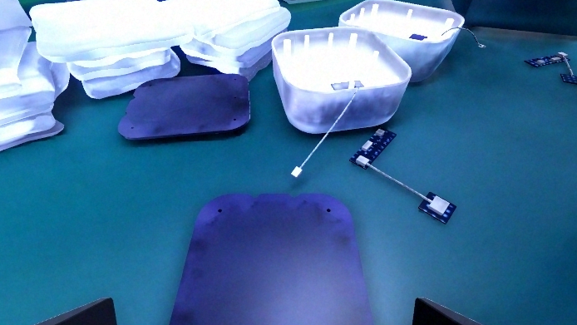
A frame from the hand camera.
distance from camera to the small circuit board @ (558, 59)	27.3 centimeters
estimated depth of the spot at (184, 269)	11.8 centimeters
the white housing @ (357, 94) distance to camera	16.9 centimeters
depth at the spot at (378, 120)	19.0 centimeters
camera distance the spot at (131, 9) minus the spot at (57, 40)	4.4 centimeters
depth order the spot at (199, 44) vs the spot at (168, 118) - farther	the spot at (199, 44)
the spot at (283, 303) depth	10.9 centimeters
